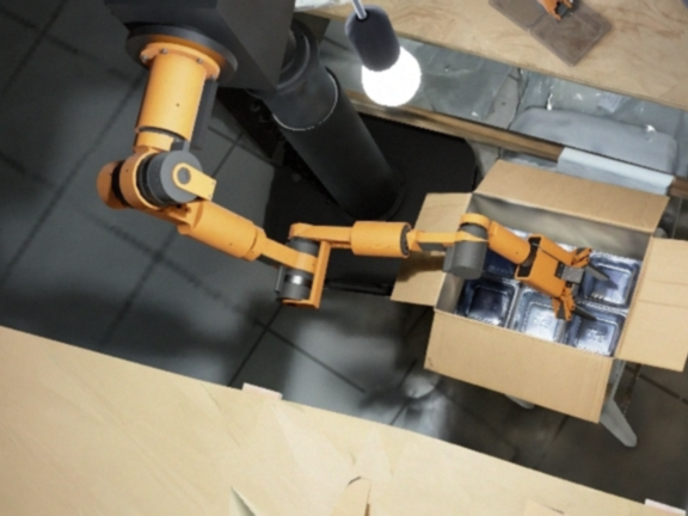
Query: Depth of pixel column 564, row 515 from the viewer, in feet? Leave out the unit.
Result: 4.7
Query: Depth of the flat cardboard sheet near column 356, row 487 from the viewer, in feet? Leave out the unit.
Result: 5.0
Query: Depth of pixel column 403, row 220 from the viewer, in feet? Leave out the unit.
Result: 8.2
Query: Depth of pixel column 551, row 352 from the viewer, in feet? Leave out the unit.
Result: 5.7
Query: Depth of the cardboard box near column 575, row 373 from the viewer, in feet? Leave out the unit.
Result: 5.6
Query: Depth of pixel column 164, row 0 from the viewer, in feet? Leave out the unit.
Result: 4.6
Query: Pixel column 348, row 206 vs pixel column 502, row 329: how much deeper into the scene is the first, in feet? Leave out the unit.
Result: 2.2
